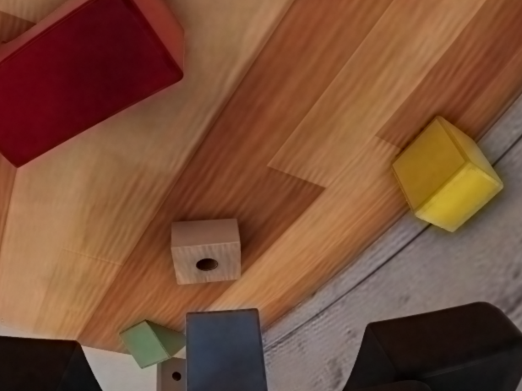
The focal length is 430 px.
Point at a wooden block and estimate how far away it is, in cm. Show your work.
Location: (209, 249)
Edge pixels: (172, 253), (240, 249)
Size in pixels = sqrt((240 - 172)^2 + (253 - 249)^2) = 68 px
Real size: about 2.9 cm
Depth = focal length * real size / size in pixels = 430 * 2.9 / 68 = 18.3 cm
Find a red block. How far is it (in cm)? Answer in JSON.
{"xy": [83, 42], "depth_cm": 9.4}
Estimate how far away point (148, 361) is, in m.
0.246
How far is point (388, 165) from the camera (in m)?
0.168
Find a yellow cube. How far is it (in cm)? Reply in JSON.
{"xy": [443, 159], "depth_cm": 14.1}
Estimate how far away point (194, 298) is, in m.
0.228
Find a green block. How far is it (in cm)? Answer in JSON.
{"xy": [160, 339], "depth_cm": 24.1}
